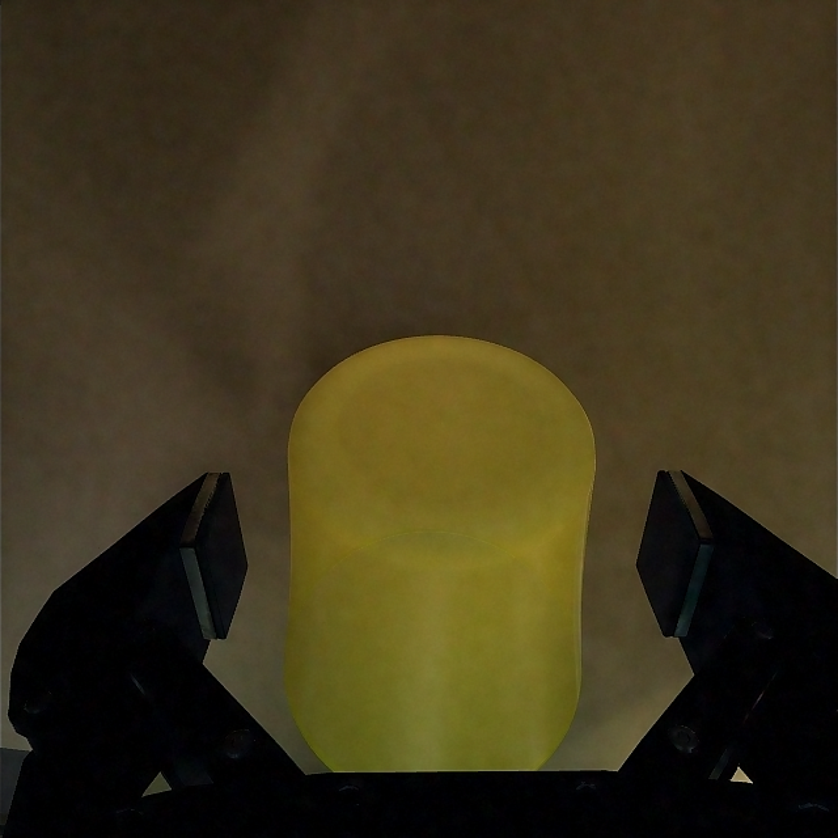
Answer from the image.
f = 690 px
Robot hand: nearer to the spot at pixel (795, 435) or to the spot at pixel (627, 449)?
The closer one is the spot at pixel (627, 449).
Please say whether the spot at pixel (263, 639) lies to the right of the robot's hand. (yes/no)
No.
How far does the arm still need to advance before the fingertips are even with the spot at pixel (263, 639)?
Looks like 0.039 m.
how about the spot at pixel (263, 639), up or down from the gripper's centerline in the gripper cam?
Down, toward the spot at pixel (263, 639).
